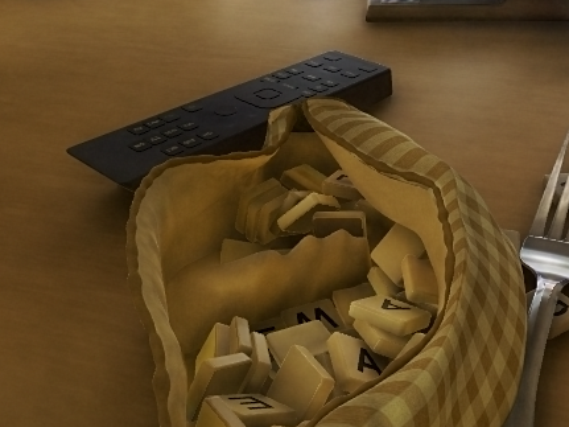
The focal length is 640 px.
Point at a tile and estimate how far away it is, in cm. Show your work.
Pixel: (264, 188)
Opposite edges: (235, 224), (268, 180)
Span in pixels = √((268 − 235)² + (224 − 180)²) = 55 px
Real span ≈ 2.2 cm
Distance = focal length × real span / span in pixels = 640 × 2.2 / 55 = 25.6 cm
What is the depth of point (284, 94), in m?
0.315
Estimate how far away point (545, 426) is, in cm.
19.1
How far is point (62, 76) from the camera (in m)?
0.396
